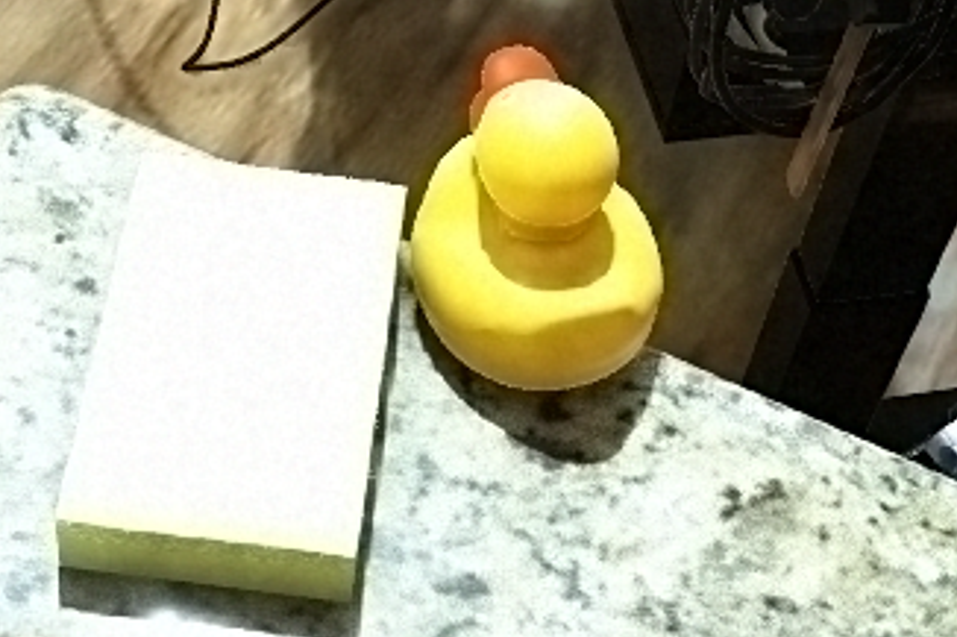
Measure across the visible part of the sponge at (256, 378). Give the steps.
Real size ≈ 7.0 cm
Edges: (91, 357), (381, 394)
Apparent size = √((381 - 91)² + (394 - 357)²) = 292 px
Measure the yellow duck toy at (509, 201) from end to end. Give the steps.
Real size ≈ 7.6 cm
Edges: (472, 103), (580, 384)
Apparent size = √((580 - 472)² + (384 - 103)²) = 301 px
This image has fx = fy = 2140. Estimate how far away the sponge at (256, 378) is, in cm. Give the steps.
Distance from the camera = focal length × real size / apparent size = 2140 × 7.0 / 292 = 51.3 cm
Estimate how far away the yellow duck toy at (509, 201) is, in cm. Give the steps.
Distance from the camera = focal length × real size / apparent size = 2140 × 7.6 / 301 = 54.0 cm
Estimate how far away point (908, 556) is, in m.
0.540
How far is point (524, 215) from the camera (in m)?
0.526
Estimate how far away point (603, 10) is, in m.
1.844
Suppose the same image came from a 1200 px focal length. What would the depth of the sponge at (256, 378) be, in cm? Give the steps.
Distance from the camera = focal length × real size / apparent size = 1200 × 7.0 / 292 = 28.8 cm
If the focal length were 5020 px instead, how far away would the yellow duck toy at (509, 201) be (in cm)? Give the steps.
Distance from the camera = focal length × real size / apparent size = 5020 × 7.6 / 301 = 126.8 cm
